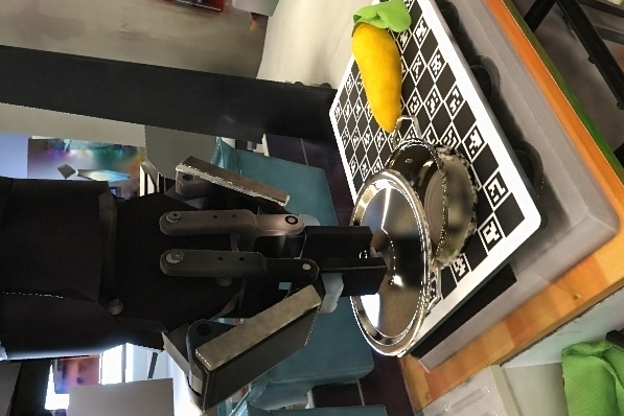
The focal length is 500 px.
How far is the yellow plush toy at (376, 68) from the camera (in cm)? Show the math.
Physical size ~ 9.5 cm
Edges: (372, 113), (384, 2)
Apparent size = sqrt((384 - 372)**2 + (113 - 2)**2) = 112 px
Depth = focal length * physical size / apparent size = 500 * 9.5 / 112 = 42.4 cm
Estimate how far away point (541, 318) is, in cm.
33.1
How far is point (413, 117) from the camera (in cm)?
35.2
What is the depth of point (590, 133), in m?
0.304
